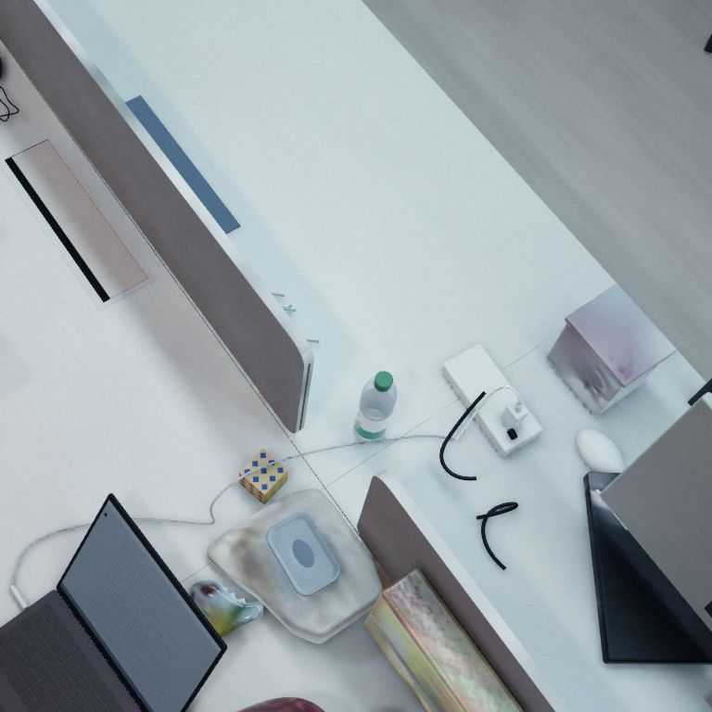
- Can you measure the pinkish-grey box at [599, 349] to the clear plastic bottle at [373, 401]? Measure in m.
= 0.41
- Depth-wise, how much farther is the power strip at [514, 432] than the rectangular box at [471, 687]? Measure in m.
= 0.38
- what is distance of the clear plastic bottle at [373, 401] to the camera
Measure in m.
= 1.56
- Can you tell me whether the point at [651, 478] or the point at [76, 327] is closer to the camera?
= point at [651, 478]
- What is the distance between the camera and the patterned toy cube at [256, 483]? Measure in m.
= 1.62
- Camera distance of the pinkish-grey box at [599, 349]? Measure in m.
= 1.67
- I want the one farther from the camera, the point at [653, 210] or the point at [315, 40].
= point at [653, 210]
